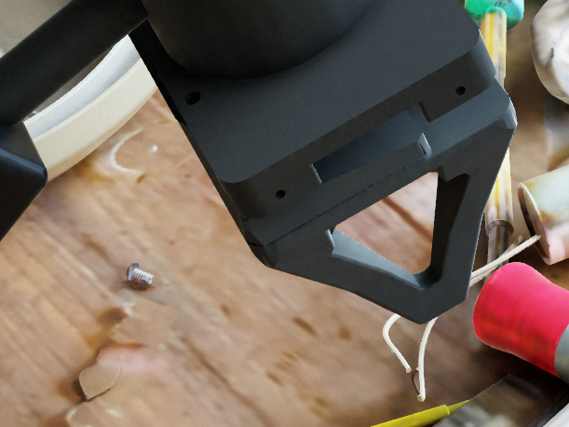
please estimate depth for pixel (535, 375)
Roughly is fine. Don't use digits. sixty-eight centimetres
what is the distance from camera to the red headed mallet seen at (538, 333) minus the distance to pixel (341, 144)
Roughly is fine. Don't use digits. fifteen centimetres
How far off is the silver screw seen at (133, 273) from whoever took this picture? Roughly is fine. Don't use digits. seventy-five centimetres
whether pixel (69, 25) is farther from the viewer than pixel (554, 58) no
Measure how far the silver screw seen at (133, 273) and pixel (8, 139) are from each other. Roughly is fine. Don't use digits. twenty-two centimetres
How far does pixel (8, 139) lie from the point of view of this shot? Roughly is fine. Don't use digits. fifty-three centimetres
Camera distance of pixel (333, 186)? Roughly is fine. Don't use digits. fifty-three centimetres
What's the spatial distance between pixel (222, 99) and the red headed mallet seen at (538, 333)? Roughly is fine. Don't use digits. seventeen centimetres
